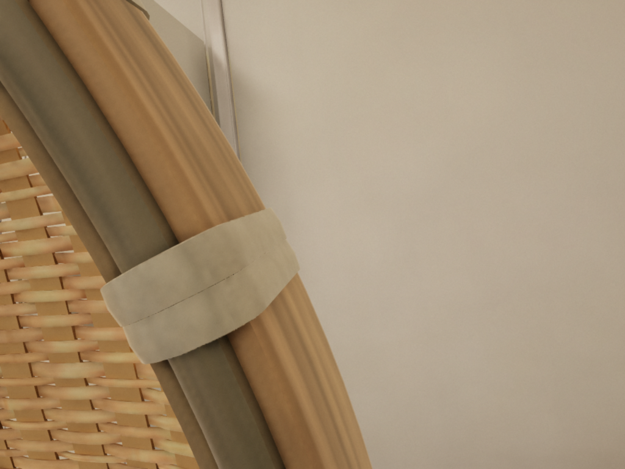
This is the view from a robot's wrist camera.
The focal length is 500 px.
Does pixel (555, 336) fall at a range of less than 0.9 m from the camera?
No.

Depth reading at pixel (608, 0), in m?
1.42 m.

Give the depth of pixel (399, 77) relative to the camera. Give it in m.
1.61 m.

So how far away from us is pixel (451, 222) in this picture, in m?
1.49 m.

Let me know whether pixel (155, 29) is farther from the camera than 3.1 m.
No.

